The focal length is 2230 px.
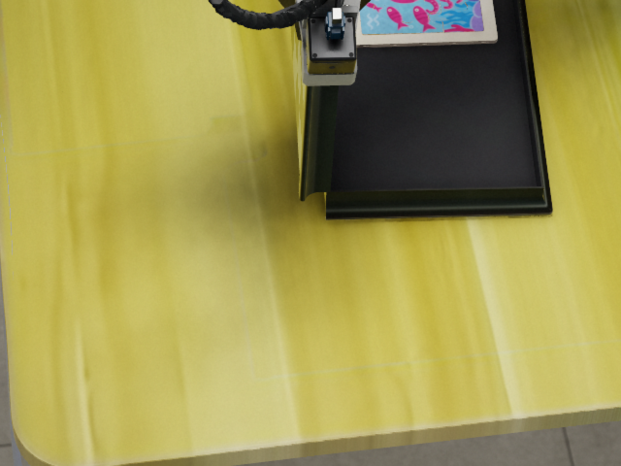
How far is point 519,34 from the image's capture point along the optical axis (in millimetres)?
1663

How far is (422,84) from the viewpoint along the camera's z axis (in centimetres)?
164.6

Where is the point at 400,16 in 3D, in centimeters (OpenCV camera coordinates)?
(6.8, -16.4, 168.0)

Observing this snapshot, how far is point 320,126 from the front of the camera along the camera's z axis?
4.925 feet

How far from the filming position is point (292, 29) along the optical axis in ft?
5.335

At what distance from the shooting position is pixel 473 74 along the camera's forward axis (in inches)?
65.07

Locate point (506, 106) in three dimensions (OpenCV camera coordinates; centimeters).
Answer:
(14.4, -9.3, 163.6)

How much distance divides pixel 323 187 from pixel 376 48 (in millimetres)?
158

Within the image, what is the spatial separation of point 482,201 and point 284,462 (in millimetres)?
793

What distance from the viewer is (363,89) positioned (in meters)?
1.642

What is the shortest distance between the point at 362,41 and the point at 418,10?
0.053 meters

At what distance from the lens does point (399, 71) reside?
65.08 inches

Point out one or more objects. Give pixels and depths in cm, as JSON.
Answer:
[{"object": "puzzle tray", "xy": [461, 38], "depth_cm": 166.8}]

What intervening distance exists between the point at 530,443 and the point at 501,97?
764 mm

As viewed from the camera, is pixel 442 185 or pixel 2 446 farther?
pixel 2 446

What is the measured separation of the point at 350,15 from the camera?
135.2 centimetres

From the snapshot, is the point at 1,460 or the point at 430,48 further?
the point at 1,460

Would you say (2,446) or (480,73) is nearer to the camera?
(480,73)
